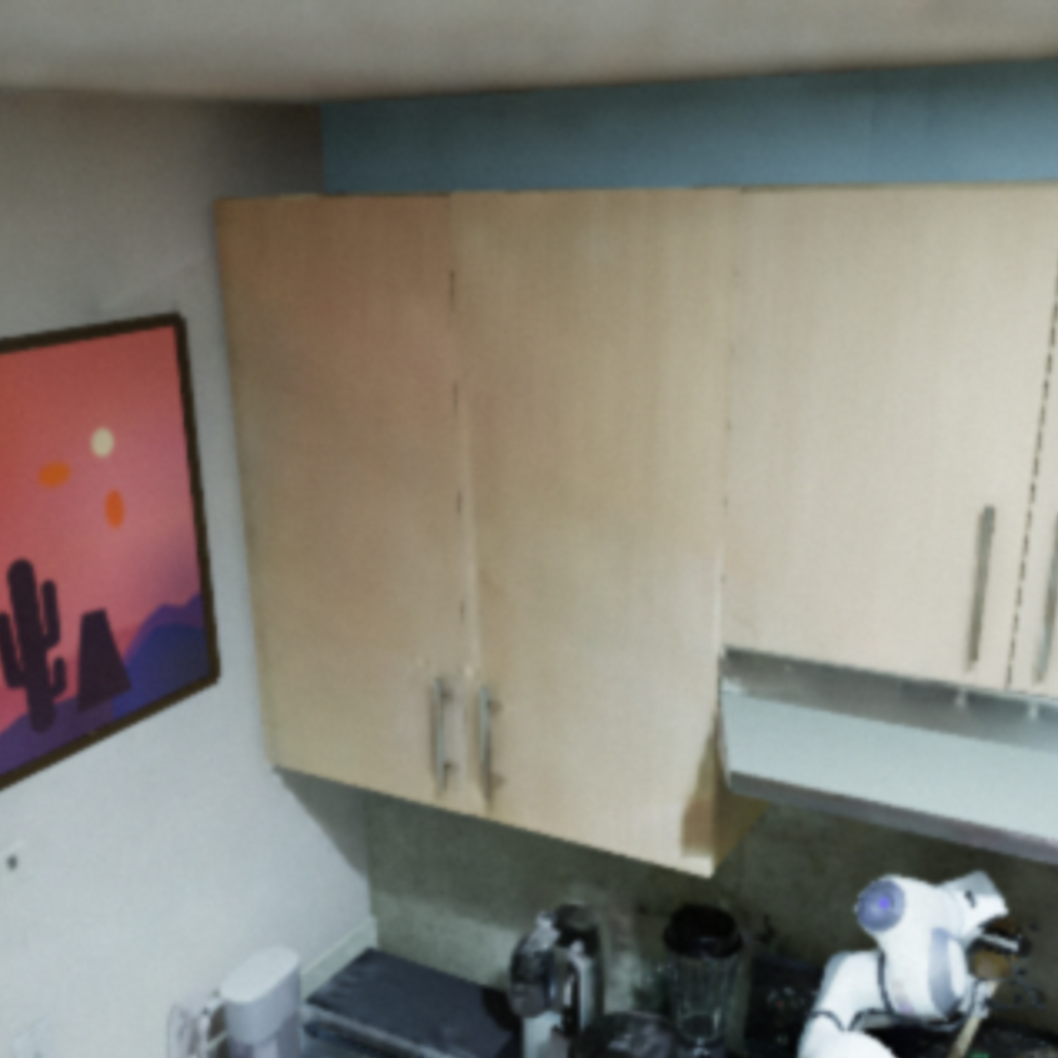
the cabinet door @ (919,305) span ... 2.0 ft
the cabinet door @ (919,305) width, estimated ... 1.3 ft
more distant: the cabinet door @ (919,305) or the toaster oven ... the toaster oven
